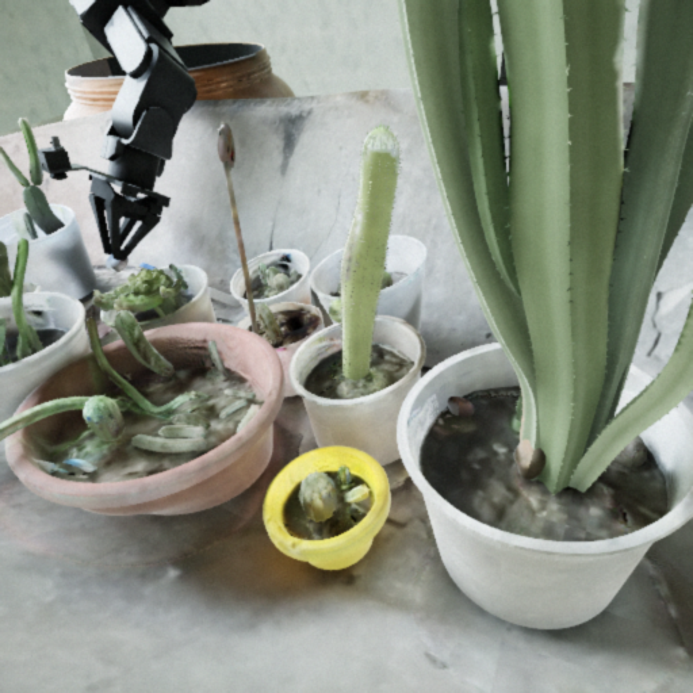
Point (647, 456) and the small yellow pot near (330, 486): distance? Give it in centimetres.

16.8

Does the white pot near (334, 427) sit beyond the 10 cm mark from the camera? (yes/no)

Yes

Please determine how far apart point (565, 378) and the terracotta pot near (39, 456) are. Give it in centimetres.

32.8

Tell which is farther away: the terracotta pot near (39, 456) or the small yellow pot near (330, 486).

terracotta pot

